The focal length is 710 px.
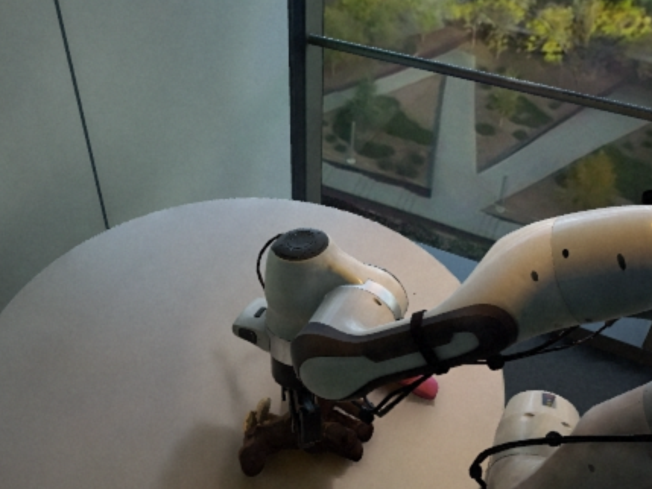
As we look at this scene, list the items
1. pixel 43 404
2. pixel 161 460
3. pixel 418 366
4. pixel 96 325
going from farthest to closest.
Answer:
pixel 96 325, pixel 43 404, pixel 161 460, pixel 418 366

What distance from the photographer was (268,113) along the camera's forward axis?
2528 mm

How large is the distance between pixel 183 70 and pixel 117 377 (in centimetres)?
107.8

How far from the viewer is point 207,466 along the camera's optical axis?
3.480 feet

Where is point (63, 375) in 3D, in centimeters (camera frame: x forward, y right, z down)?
(118.8, -44.7, 22.3)

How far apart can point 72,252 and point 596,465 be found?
107.7cm

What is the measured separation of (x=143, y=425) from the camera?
1114 mm

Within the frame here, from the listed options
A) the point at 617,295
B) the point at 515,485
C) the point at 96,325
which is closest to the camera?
the point at 617,295

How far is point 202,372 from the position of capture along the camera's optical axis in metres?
1.199

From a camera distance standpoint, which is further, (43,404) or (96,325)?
(96,325)

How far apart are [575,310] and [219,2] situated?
166.4cm

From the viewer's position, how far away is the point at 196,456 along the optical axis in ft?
3.524

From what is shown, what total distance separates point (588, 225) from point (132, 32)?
1405 mm

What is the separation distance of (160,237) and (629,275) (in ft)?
3.421

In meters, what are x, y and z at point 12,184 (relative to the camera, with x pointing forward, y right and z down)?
(1.550, -0.698, -0.134)

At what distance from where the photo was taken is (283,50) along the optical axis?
2.485 meters

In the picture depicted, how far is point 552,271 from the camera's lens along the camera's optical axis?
670mm

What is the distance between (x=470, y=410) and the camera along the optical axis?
1151 mm

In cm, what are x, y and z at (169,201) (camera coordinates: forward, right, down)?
(213.2, -47.7, -13.2)

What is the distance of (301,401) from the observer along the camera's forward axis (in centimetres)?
96.8

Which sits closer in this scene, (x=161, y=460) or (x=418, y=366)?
(x=418, y=366)

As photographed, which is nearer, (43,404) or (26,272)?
(43,404)

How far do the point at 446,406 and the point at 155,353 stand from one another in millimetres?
505
